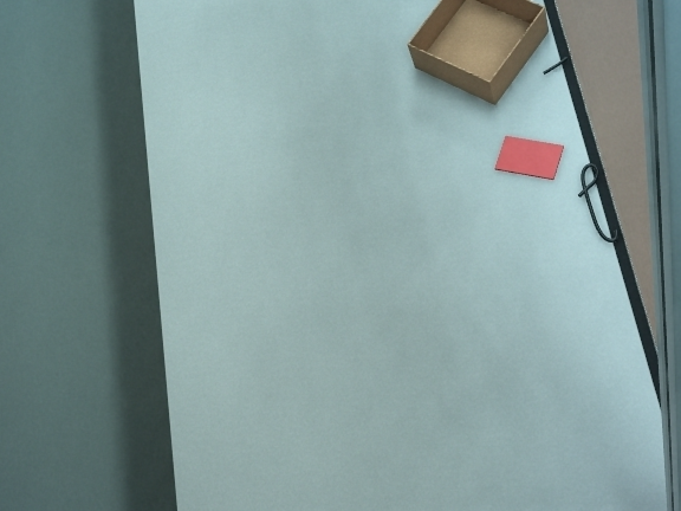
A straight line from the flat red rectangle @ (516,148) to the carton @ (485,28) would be 0.8 ft long.
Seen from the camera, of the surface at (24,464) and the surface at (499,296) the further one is the surface at (24,464).
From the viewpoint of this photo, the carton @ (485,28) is 7.3 ft away.
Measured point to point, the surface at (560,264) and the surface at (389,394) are 1.1 ft apart.
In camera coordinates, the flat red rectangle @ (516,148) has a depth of 6.9 ft.
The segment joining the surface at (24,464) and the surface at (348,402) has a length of 3.9 ft.
